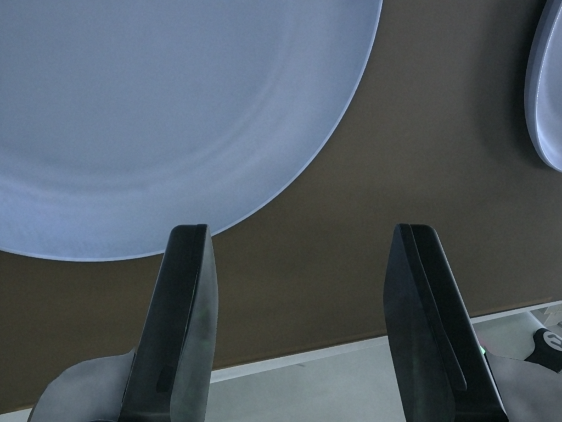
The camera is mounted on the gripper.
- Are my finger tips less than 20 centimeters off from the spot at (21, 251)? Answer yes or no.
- Yes.
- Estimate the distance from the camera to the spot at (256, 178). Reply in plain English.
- The distance between the camera and the spot at (256, 178) comes out to 23.9 centimeters.
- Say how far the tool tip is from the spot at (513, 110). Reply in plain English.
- Distance from the claw tips to the spot at (513, 110) is estimated at 30.5 centimeters.
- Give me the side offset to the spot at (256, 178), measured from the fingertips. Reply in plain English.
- Compared with the fingertips, the spot at (256, 178) sits off to the side by 1.7 centimeters to the left.
